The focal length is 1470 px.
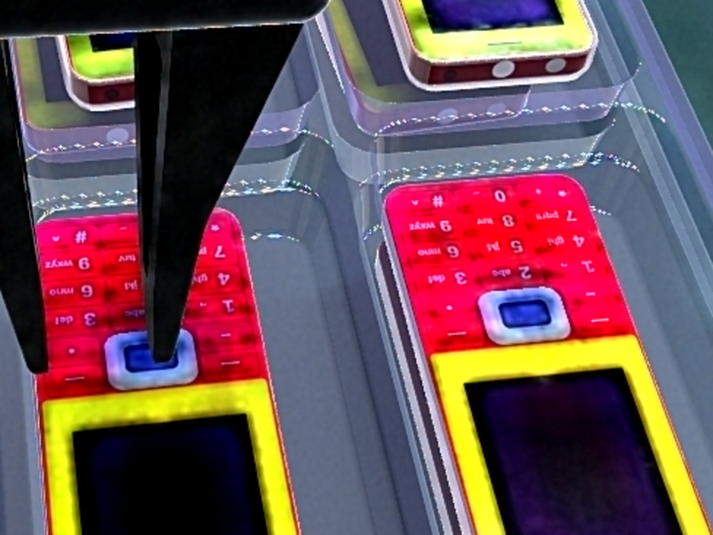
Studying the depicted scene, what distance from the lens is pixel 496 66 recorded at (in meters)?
0.403

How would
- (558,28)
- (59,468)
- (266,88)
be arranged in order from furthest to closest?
(558,28) > (59,468) > (266,88)

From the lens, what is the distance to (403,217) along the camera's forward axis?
0.362 metres

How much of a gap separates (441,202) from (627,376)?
64 mm

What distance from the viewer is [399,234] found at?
358 millimetres

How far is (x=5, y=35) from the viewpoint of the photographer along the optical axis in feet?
0.452

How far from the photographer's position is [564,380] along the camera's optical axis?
1.102 feet

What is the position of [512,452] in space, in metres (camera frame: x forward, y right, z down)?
(0.322, 0.034, 0.041)

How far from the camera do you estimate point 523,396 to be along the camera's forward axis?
13.07 inches

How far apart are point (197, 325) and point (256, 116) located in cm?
11.8

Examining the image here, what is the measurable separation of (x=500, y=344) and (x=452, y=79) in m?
0.093

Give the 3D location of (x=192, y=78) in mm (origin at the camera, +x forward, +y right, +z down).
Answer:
(217, -24, -28)

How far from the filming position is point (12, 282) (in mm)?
238

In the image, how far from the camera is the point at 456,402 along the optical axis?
1.079 feet

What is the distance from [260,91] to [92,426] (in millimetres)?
120

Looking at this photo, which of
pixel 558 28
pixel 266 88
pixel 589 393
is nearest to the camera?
pixel 266 88

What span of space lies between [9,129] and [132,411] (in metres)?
0.115

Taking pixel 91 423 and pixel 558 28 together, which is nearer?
pixel 91 423

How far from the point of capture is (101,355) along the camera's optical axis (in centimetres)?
32.7

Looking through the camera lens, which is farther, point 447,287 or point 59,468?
point 447,287

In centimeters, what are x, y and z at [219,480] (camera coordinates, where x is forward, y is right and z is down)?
(31.0, -2.9, 4.5)
